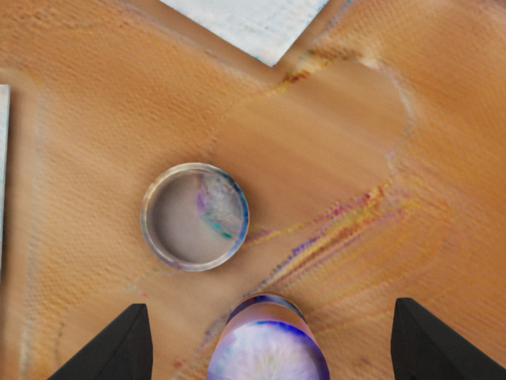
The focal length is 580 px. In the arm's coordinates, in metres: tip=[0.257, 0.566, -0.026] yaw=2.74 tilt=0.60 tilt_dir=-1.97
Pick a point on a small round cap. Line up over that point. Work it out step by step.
Small round cap: at (184, 210)
Where the gripper would land: (269, 303)
Error right in the image ≈ -0.021 m
Error up in the image ≈ 0.025 m
Image right, in the arm's axes = (cos(yaw), sin(yaw)) = (cos(2.74), sin(2.74)) = (-0.920, 0.391)
Image up, in the arm's axes = (-sin(yaw), cos(yaw)) = (-0.391, -0.920)
Move = error right × image right + error up × image up = -0.021 × (-0.920, 0.391) + 0.025 × (-0.391, -0.920) = (0.010, -0.031) m
Target = tip + move = (0.257, 0.566) + (0.010, -0.031) = (0.267, 0.535) m
Length of the move = √(0.010² + (-0.031)²) = 0.033 m
Lined up already (within 0.02 m)? 0.033 ≥ 0.02, so no
